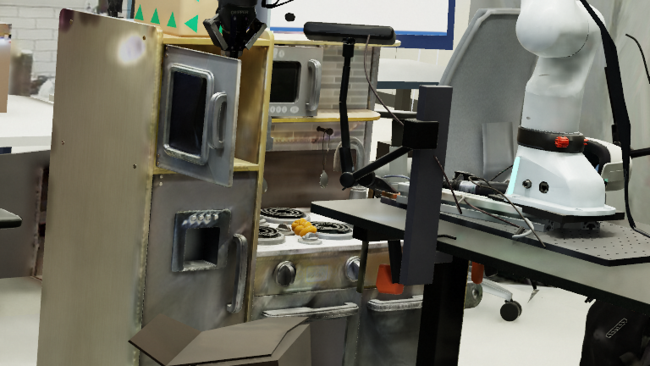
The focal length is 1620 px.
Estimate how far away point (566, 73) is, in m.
3.100
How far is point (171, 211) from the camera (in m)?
3.226
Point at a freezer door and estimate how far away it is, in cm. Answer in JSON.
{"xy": [187, 76], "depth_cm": 309.0}
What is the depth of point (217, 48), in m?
3.438
